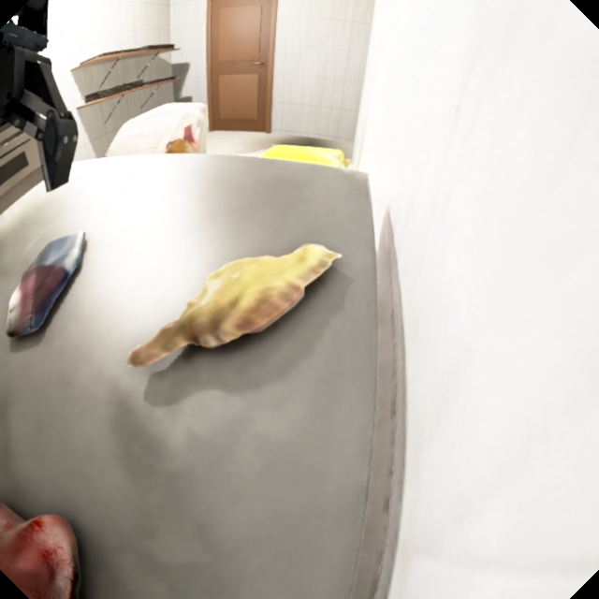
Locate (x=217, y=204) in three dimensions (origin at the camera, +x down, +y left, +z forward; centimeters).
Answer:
(-9.6, 8.3, 26.1)

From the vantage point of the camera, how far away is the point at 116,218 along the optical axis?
242 millimetres

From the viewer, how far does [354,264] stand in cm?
21.2

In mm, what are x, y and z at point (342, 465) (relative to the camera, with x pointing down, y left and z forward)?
(79, -20, 115)

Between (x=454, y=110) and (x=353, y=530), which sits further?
(x=454, y=110)

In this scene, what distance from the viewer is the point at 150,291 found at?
0.587 feet

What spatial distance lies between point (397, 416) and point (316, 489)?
8.2 centimetres

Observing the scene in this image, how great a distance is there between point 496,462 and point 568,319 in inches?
1.92

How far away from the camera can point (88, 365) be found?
135 millimetres

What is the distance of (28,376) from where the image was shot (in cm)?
12.0

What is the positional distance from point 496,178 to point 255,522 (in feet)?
0.60

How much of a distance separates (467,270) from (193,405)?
5.95 inches

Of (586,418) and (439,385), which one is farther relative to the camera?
(439,385)

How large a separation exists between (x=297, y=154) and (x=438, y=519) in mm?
1451

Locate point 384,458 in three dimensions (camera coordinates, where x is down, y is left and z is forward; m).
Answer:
(0.110, -0.059, 0.165)

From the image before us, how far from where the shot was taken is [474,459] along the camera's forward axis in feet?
0.24

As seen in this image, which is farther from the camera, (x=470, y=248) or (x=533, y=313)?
(x=470, y=248)

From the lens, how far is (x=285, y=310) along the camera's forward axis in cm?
17.1

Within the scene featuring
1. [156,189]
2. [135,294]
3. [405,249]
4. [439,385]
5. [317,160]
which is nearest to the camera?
[439,385]

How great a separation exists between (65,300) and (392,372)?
266 mm

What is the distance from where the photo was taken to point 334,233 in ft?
0.78

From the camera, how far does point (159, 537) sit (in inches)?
3.22

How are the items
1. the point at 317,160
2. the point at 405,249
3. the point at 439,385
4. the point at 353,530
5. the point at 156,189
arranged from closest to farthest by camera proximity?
the point at 353,530
the point at 439,385
the point at 405,249
the point at 156,189
the point at 317,160
